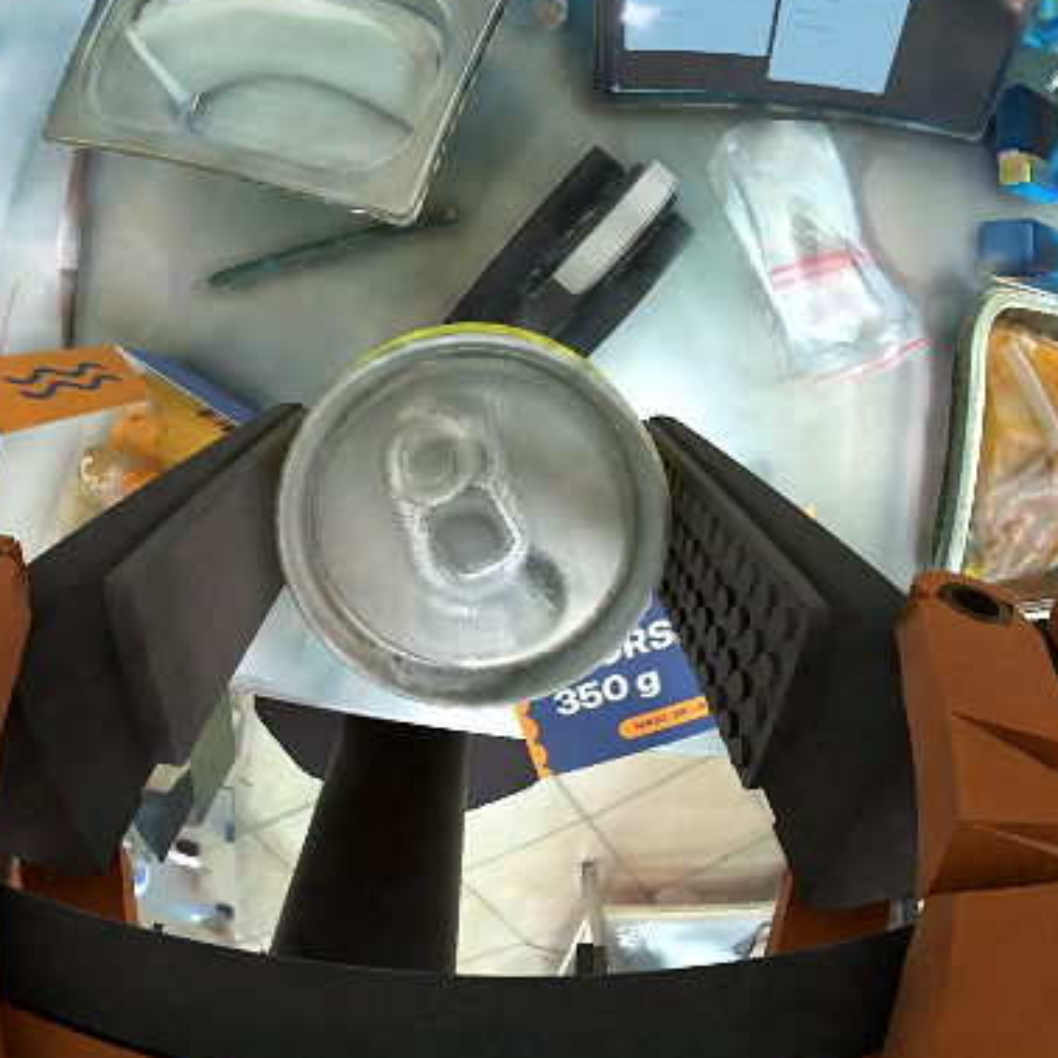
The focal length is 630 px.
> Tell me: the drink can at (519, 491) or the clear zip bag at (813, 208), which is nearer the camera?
drink can
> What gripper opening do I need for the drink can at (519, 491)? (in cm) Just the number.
5.1
